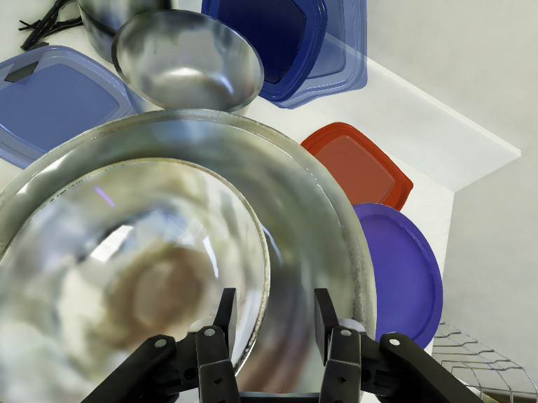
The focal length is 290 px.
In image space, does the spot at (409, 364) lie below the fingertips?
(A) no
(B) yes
B
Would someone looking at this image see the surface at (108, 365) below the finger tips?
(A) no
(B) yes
B
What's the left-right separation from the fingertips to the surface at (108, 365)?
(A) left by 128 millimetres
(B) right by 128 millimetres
A
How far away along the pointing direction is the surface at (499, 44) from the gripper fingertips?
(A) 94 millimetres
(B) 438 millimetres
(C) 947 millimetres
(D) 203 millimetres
D
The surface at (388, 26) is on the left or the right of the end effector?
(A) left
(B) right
B
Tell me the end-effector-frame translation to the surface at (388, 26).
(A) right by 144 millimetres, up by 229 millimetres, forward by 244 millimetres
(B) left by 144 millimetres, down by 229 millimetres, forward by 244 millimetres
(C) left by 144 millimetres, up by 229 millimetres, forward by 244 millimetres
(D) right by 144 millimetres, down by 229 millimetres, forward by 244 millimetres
A
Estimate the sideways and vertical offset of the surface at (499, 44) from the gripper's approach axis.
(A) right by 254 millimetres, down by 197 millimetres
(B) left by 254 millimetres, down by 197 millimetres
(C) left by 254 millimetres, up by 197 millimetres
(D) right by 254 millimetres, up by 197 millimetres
D
